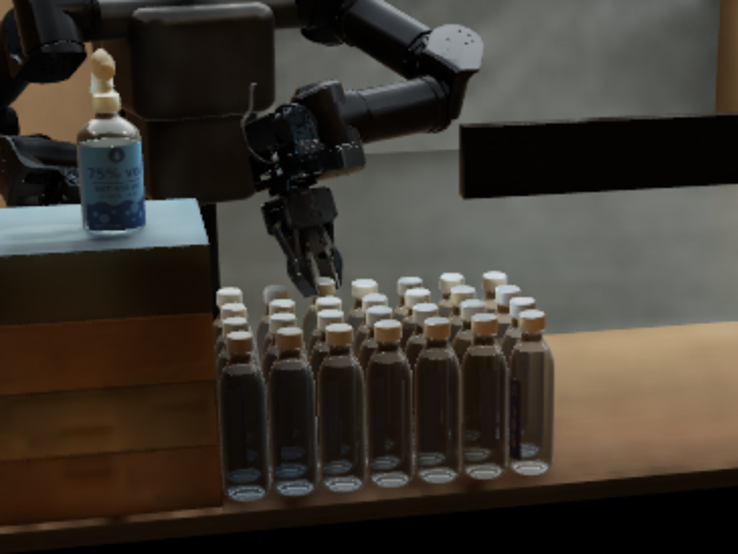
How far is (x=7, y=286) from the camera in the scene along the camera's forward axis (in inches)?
69.98

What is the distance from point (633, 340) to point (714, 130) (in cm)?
67.1

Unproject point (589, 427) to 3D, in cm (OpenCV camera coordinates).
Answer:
(29.6, 20.2, 211.5)

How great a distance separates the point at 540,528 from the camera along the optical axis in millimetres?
2007

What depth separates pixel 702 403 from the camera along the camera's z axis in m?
2.195

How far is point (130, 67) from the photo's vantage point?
2.385 m

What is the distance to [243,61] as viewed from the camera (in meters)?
2.416

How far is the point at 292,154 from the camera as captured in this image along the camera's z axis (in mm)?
2064

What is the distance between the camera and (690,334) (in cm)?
249.6

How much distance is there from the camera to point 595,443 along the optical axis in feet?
6.754

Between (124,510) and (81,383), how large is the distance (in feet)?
0.545

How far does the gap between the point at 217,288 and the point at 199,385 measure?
0.888m

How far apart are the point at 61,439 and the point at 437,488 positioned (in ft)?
1.489

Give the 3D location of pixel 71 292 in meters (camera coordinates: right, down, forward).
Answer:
(-0.333, 0.018, 1.791)
